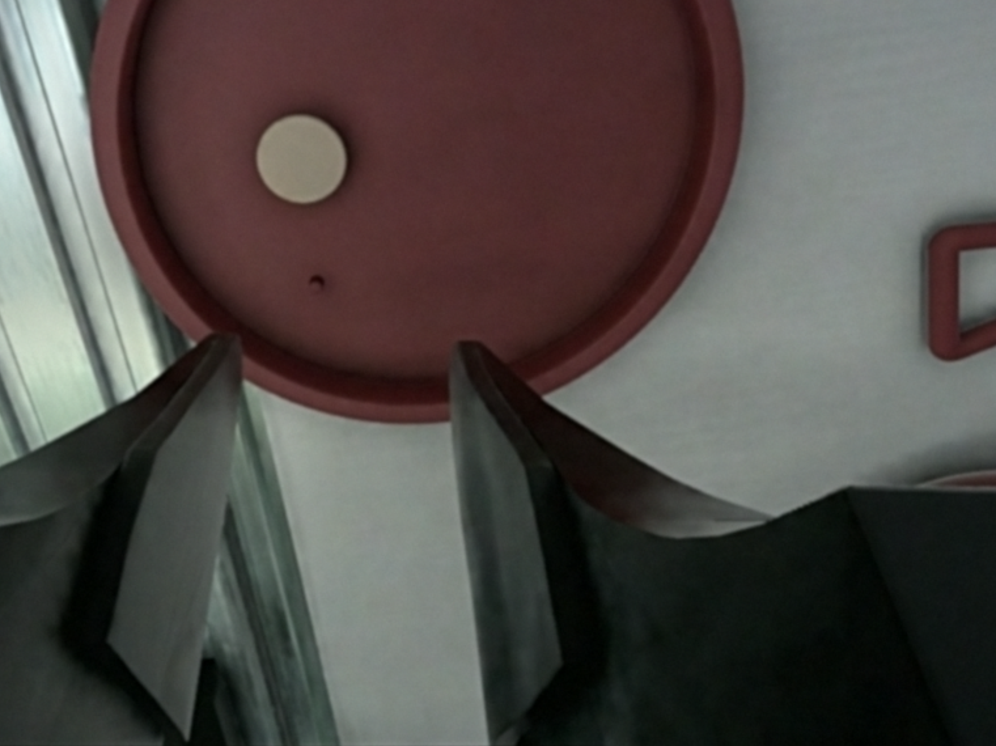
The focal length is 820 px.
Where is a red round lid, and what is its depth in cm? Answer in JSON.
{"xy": [369, 85], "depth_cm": 19.1}
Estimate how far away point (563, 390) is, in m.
0.234
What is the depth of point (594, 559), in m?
0.077
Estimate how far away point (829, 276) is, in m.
0.218
